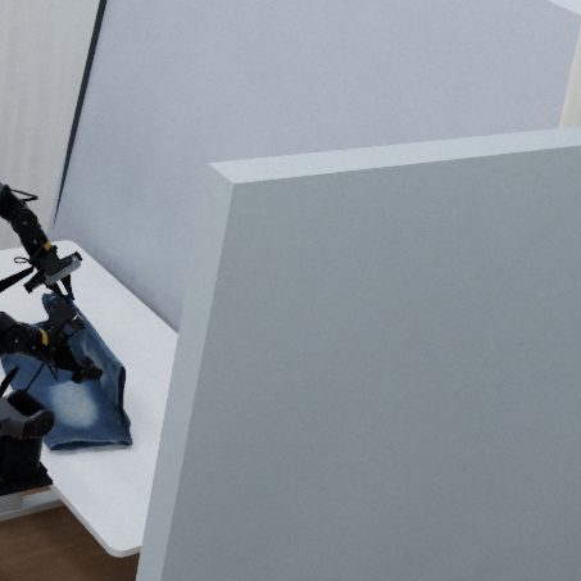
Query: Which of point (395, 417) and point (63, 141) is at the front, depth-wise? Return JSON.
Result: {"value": "point (395, 417)"}
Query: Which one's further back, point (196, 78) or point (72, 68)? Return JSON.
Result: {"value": "point (72, 68)"}
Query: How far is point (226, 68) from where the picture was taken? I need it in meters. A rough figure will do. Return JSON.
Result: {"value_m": 3.3}
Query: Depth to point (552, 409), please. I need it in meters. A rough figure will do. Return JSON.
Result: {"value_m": 2.4}
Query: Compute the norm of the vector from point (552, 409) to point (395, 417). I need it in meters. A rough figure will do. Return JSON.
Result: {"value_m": 0.4}
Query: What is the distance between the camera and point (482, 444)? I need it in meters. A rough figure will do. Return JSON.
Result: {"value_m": 2.3}
